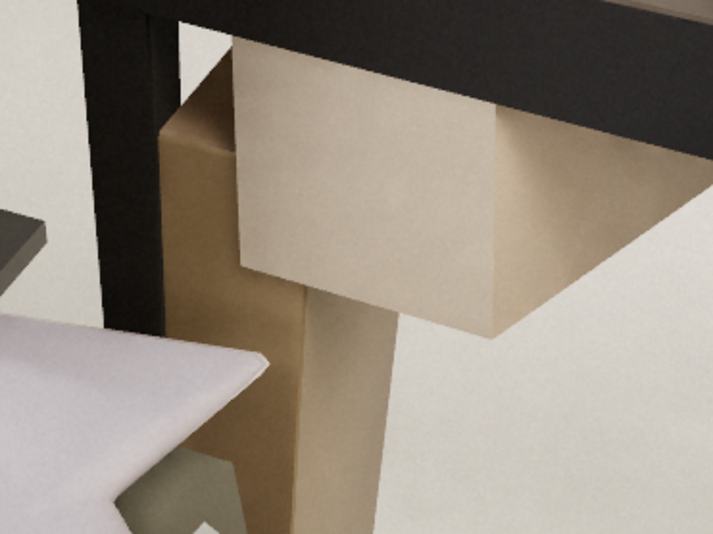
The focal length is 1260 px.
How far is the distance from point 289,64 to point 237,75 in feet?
0.102

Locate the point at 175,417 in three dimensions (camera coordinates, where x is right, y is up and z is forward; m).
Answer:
(-0.081, -0.068, 0.575)

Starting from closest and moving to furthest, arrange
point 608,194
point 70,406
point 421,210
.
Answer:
1. point 70,406
2. point 421,210
3. point 608,194

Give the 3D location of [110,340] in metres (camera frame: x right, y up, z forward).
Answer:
(-0.119, -0.036, 0.617)

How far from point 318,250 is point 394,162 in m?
0.081

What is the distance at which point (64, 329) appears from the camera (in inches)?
24.48

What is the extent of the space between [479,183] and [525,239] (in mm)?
57

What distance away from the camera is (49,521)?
1.722 ft

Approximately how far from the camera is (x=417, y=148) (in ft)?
2.074

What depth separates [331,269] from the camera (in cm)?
70.2

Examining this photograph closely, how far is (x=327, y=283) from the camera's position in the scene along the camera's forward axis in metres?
0.709

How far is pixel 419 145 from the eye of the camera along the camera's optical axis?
630 millimetres

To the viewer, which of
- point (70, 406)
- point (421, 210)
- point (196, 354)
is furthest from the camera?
point (421, 210)

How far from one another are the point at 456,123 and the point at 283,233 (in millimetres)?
131

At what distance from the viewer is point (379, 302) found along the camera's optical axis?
705mm

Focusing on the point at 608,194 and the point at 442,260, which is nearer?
the point at 442,260

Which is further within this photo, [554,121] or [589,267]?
[589,267]

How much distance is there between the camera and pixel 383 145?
0.638 meters

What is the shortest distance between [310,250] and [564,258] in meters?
0.143

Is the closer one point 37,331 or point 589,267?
point 37,331

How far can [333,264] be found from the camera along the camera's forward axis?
69.9cm

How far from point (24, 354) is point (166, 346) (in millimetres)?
66

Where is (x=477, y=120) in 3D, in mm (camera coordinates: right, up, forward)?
(59, 71, 610)
